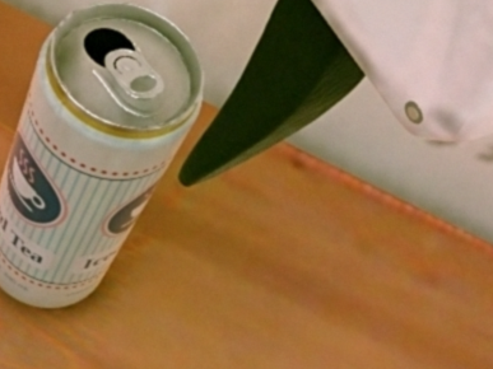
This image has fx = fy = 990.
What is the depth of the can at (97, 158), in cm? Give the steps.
Physical size ≈ 5.4 cm
Edges: (15, 134), (160, 178)
Size in the image = √((160 - 15)² + (178 - 134)²) = 152 px
Depth = focal length · physical size / size in the image = 990 · 5.4 / 152 = 35.2 cm
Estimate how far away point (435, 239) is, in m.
0.510
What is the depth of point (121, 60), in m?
0.327
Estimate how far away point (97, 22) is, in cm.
33.6
